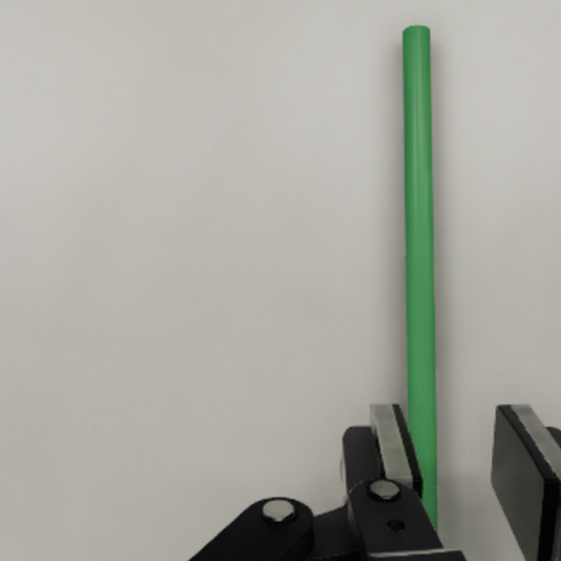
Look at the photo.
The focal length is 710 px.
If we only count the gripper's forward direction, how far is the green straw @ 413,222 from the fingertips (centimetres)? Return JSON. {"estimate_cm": 4.6}
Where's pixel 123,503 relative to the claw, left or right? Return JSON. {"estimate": "left"}
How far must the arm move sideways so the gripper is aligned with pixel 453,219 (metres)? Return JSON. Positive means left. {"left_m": -0.010}
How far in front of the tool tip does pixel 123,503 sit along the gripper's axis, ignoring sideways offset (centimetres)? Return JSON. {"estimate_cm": 2.1}
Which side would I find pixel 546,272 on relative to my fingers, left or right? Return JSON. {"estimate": "right"}
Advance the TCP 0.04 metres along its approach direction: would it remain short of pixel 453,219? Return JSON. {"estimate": true}
